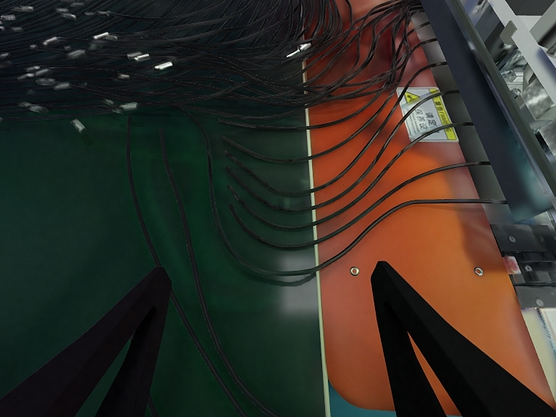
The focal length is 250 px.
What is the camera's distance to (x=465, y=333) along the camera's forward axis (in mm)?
181

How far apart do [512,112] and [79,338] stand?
0.349m

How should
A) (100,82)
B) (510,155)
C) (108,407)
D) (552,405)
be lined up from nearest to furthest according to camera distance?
1. (108,407)
2. (552,405)
3. (510,155)
4. (100,82)

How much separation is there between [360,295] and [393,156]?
140 millimetres

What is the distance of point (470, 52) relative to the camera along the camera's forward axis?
0.836ft

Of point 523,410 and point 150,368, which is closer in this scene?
point 523,410

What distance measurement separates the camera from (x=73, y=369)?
0.206 ft

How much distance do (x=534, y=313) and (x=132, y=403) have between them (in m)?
0.249

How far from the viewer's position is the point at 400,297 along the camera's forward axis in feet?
0.277

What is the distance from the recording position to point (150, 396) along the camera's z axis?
163 mm

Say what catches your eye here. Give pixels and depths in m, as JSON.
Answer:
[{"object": "black cable", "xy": [375, 160], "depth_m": 0.242}]

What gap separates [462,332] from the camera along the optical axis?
0.182 metres

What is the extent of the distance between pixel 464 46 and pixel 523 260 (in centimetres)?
22.1

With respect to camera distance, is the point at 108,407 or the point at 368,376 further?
the point at 368,376

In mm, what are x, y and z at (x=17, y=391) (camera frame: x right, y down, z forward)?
(-60, 42, 58)

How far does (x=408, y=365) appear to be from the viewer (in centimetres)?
8.9

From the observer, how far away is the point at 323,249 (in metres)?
0.208

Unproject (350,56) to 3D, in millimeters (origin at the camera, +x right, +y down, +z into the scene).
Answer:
(91, -191, 317)
